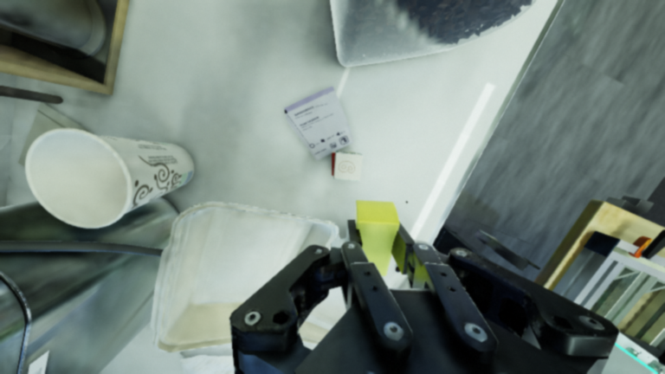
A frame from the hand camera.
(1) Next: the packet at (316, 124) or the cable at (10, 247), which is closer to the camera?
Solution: the cable
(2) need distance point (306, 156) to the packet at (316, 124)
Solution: approximately 4.5 centimetres
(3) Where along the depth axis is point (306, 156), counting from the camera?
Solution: approximately 29.6 centimetres
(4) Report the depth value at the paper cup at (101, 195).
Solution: approximately 23.2 centimetres
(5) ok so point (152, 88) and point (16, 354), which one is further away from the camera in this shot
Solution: point (152, 88)
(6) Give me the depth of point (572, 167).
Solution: approximately 116.9 centimetres
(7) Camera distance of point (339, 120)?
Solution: approximately 28.2 centimetres
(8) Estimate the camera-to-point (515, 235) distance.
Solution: approximately 125.3 centimetres
